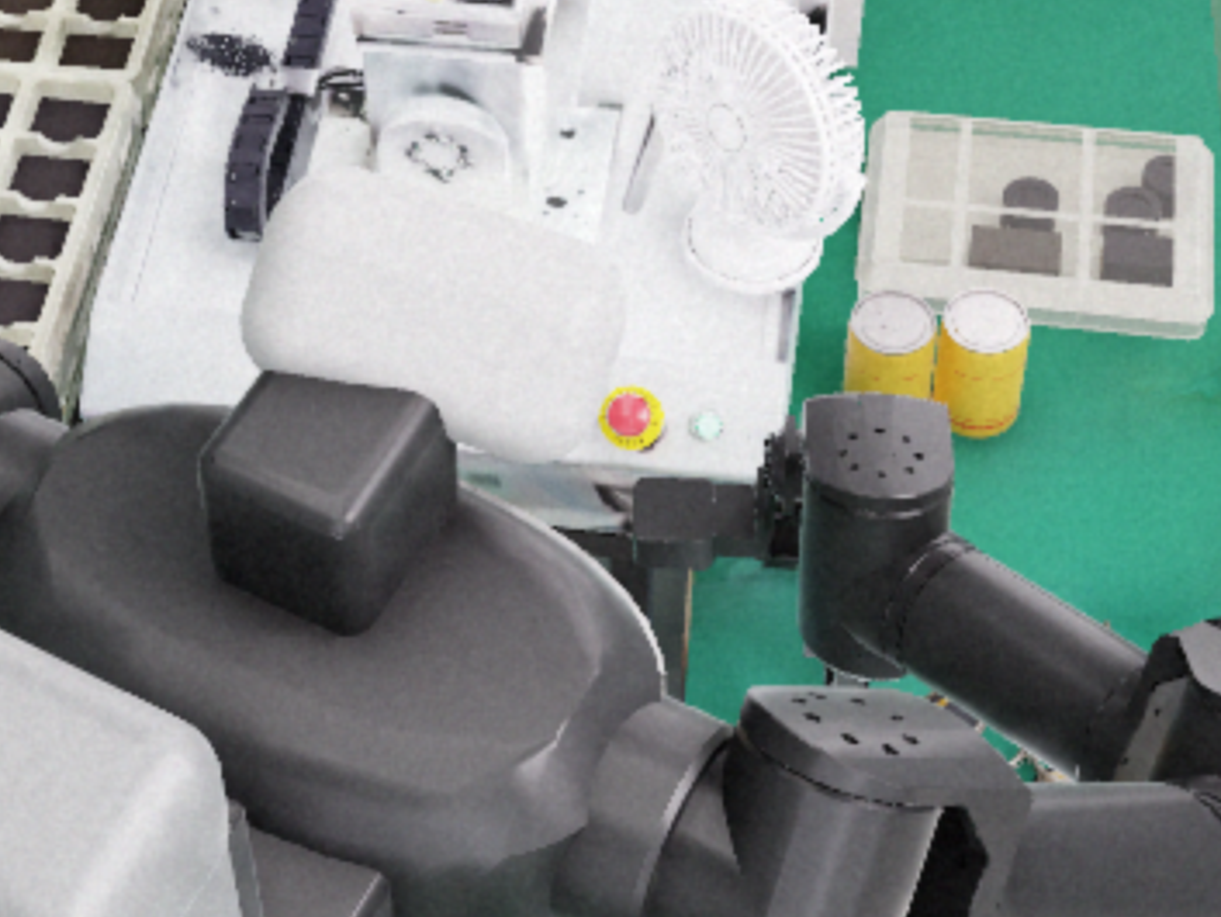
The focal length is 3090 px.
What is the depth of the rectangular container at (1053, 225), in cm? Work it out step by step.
True span ≈ 23.3 cm
Edge pixels: (861, 209), (1213, 239)
Span in pixels = √((1213 − 861)² + (239 − 209)²) = 353 px
Distance = focal length × true span / span in pixels = 3090 × 23.3 / 353 = 204.0 cm
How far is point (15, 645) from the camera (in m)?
1.12
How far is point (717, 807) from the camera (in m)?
1.24
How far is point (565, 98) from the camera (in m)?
2.08
